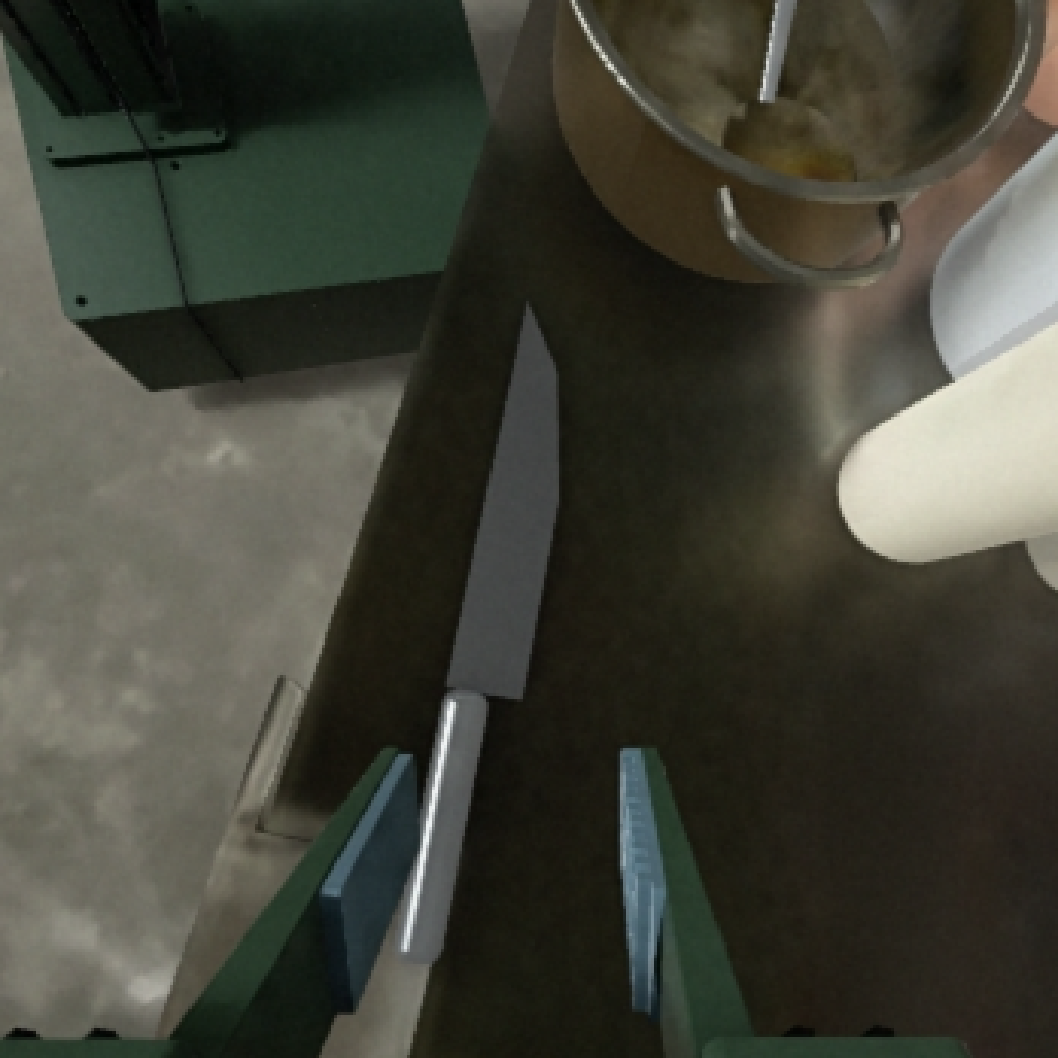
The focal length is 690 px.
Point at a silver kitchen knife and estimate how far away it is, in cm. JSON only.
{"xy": [524, 454], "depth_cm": 31.8}
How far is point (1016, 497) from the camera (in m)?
0.251
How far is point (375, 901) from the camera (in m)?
0.117
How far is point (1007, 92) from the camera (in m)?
0.284
